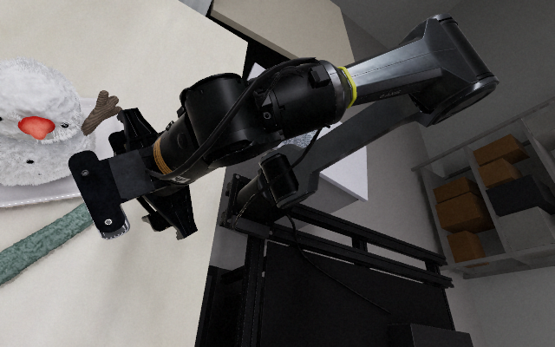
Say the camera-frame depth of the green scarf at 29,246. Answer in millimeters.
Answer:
Roughly 371 millimeters
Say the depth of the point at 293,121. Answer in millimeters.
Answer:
Roughly 213 millimeters
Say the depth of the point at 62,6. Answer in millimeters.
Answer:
Roughly 588 millimeters
